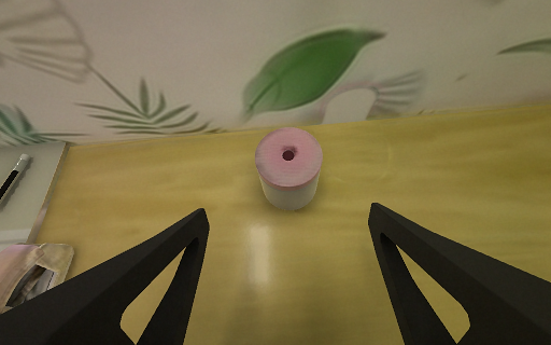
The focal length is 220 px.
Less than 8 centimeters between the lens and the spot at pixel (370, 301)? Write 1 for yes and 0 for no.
0

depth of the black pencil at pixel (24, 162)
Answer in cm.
22.2 centimeters

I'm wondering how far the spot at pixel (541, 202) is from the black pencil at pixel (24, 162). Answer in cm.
46.9 centimeters

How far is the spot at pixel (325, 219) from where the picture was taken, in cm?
18.9 centimeters

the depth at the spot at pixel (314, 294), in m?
0.167 meters

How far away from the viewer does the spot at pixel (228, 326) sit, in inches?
6.4 inches

